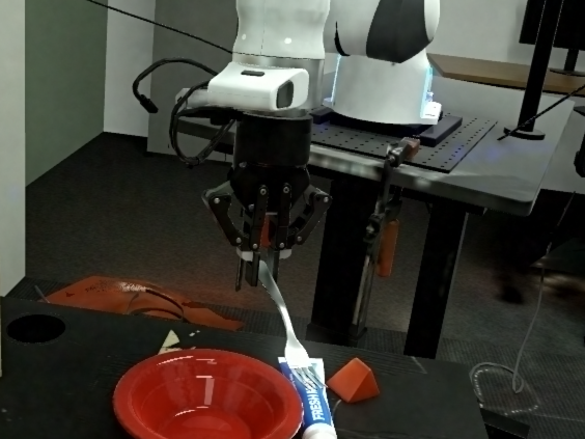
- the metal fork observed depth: 66.9 cm
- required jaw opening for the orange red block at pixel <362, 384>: 4.4 cm
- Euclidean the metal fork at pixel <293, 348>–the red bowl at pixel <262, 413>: 9.8 cm
